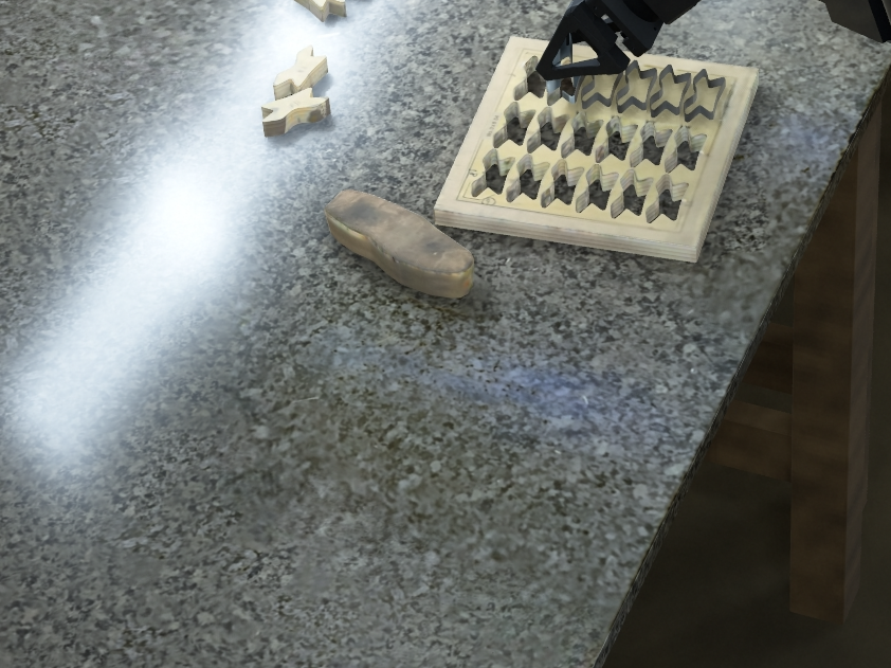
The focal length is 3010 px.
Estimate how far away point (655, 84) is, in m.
2.490
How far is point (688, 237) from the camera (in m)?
2.349
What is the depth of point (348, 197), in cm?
237.1
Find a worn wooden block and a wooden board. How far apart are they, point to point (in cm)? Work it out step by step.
Worn wooden block: pixel (394, 248), depth ≈ 232.6 cm
Wooden board: pixel (713, 107), depth ≈ 245.4 cm
Gap across the image ≈ 27.4 cm
Depth gap = 245.4 - 232.6 = 12.8 cm
Total distance = sqrt(gap across the image^2 + depth gap^2) = sqrt(27.4^2 + 12.8^2) = 30.2 cm
